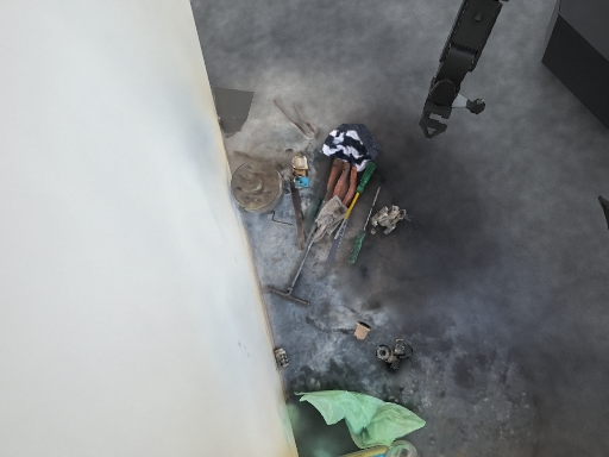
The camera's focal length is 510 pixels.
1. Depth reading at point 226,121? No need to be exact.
approximately 5ft
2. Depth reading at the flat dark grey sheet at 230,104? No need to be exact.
approximately 5ft
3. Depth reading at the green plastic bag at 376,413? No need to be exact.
approximately 4ft
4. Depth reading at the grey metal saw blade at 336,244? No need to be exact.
approximately 5ft
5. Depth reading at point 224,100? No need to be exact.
approximately 6ft
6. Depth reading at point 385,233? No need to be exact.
approximately 5ft
